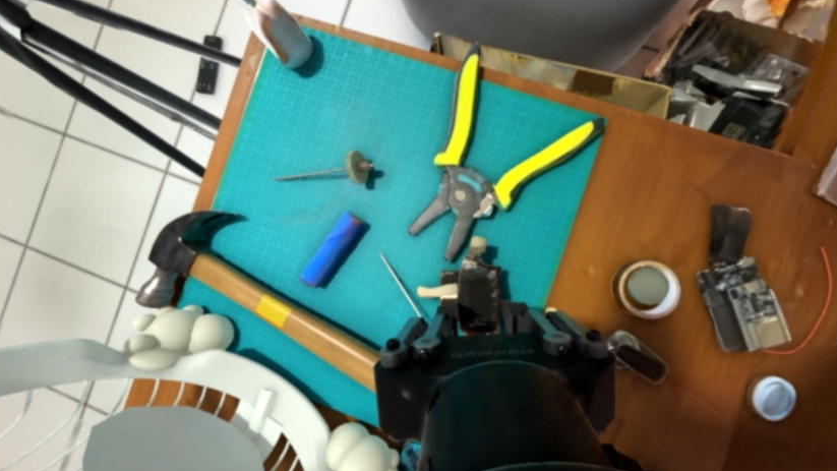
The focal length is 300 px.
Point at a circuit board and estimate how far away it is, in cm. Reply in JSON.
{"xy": [758, 320], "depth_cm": 21.7}
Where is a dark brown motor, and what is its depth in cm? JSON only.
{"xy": [472, 293], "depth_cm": 22.3}
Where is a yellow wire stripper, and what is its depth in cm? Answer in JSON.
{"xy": [463, 186], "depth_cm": 24.5}
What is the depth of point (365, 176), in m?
0.26
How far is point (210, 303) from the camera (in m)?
0.27
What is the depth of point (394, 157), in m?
0.26
